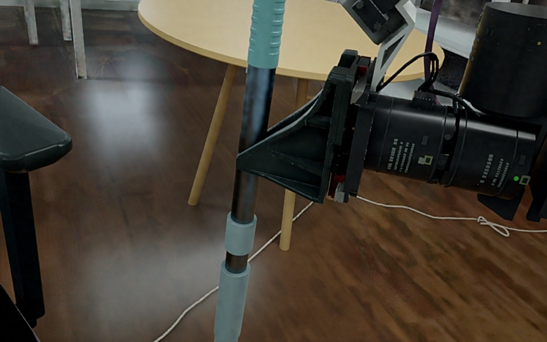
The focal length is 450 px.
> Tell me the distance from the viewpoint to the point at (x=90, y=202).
In camera coordinates, the point at (x=90, y=202) has a depth of 1.73 m.
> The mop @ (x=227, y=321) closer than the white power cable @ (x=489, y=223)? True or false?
true
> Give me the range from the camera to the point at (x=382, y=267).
The point at (x=382, y=267) lies at roughly 1.65 m from the camera.
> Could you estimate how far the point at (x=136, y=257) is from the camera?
Seen from the camera, the point at (x=136, y=257) lies at a depth of 1.51 m.
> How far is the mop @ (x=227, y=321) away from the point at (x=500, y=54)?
The segment joining the mop @ (x=227, y=321) and the point at (x=500, y=54) has a length of 0.35 m.
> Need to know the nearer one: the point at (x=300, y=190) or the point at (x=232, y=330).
In this photo, of the point at (x=300, y=190) and the point at (x=232, y=330), the one closer to the camera is the point at (x=300, y=190).
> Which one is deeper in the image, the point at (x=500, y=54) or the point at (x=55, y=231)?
When the point at (x=55, y=231) and the point at (x=500, y=54) are compared by camera distance, the farther is the point at (x=55, y=231).
